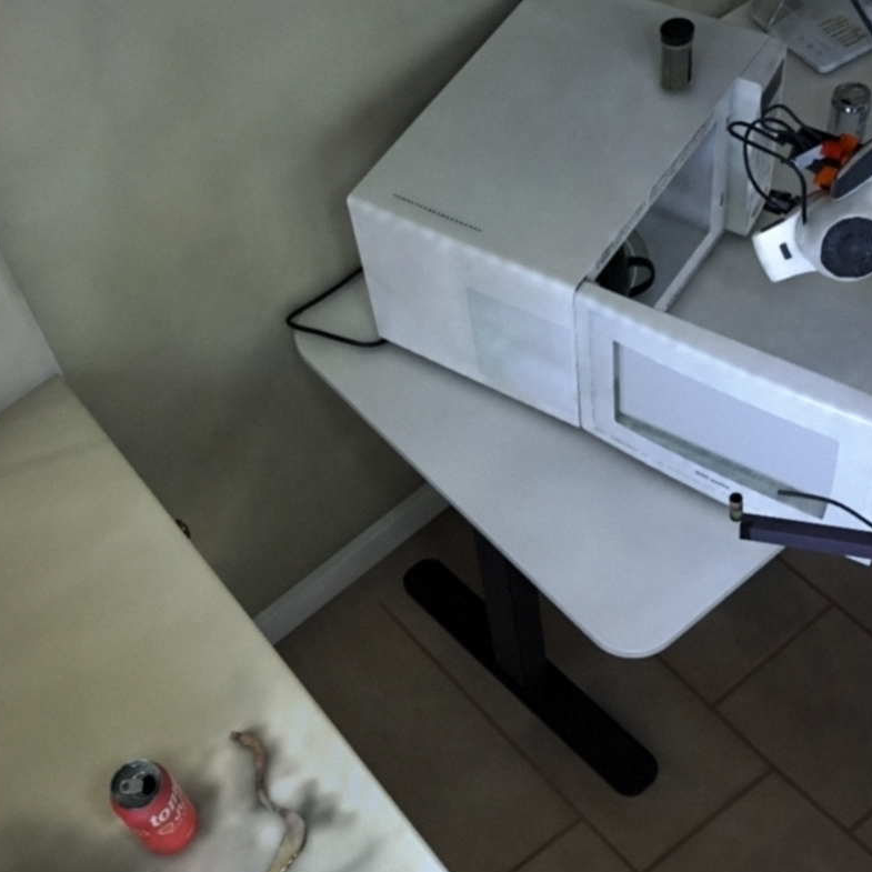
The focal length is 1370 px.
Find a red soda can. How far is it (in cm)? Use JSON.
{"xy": [166, 807], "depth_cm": 140.3}
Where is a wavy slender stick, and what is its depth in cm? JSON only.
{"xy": [298, 825], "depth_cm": 146.7}
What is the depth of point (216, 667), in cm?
159.9
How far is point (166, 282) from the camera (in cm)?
194.9
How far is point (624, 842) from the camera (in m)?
2.36
